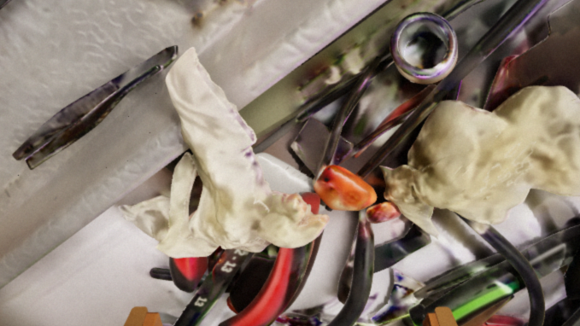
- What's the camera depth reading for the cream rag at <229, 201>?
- Approximately 14.3 centimeters
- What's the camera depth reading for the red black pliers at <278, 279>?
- Approximately 17.1 centimeters
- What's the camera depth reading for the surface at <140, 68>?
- Approximately 15.8 centimeters
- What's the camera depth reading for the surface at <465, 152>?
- Approximately 14.9 centimeters
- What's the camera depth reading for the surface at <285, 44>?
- Approximately 13.1 centimeters
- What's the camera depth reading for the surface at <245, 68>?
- Approximately 13.7 centimeters
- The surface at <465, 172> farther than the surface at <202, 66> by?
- Approximately 2.8 centimeters
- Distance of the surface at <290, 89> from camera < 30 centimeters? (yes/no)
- Yes
